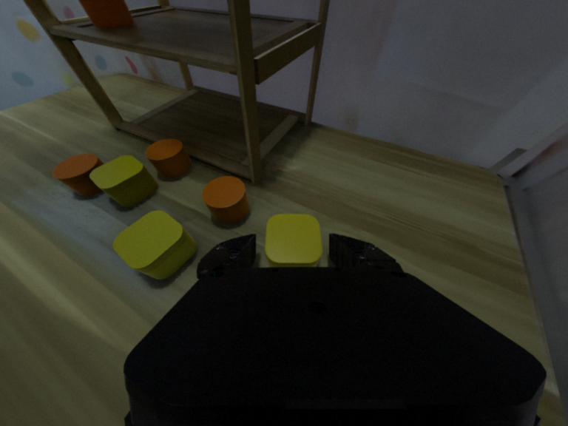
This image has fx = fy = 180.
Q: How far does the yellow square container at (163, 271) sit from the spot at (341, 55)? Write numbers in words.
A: Forty centimetres.
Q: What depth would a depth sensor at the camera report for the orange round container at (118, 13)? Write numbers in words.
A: Twenty-four centimetres.
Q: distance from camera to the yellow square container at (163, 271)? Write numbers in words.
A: Eighteen centimetres.
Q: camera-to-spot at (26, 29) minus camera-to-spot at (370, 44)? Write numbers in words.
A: Twelve centimetres.
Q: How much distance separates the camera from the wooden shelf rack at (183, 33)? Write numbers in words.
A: Twenty-three centimetres.
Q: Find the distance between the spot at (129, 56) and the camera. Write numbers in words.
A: Forty-nine centimetres.
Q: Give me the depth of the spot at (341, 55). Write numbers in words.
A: Twenty-nine centimetres.
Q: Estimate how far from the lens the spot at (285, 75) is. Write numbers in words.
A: Thirty-seven centimetres.
